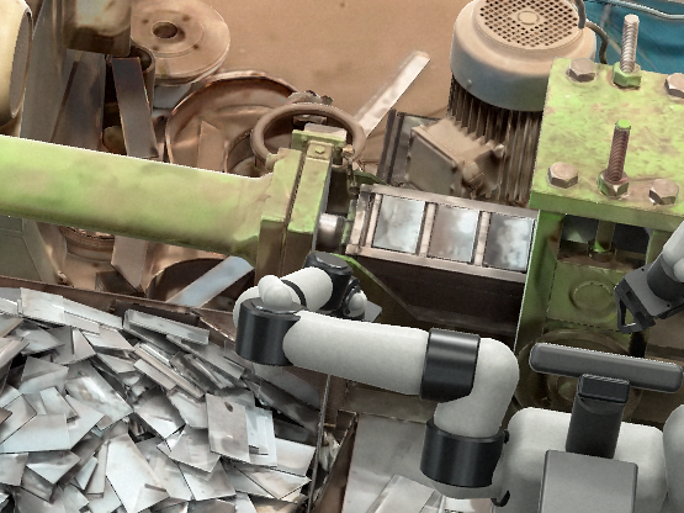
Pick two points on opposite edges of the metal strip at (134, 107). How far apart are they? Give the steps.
True span ≈ 5.5 cm
Edge pixels: (119, 110), (148, 105)
Span in pixels = sqrt((148 - 119)^2 + (110 - 105)^2) = 29 px
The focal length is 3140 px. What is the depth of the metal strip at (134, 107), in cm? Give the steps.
Distance = focal length * true span / span in pixels = 3140 * 5.5 / 29 = 595.5 cm
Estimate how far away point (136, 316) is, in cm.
435.3
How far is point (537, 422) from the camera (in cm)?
378.2
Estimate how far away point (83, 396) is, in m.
4.22
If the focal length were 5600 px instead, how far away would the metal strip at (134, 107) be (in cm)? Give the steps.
Distance = focal length * true span / span in pixels = 5600 * 5.5 / 29 = 1062.1 cm
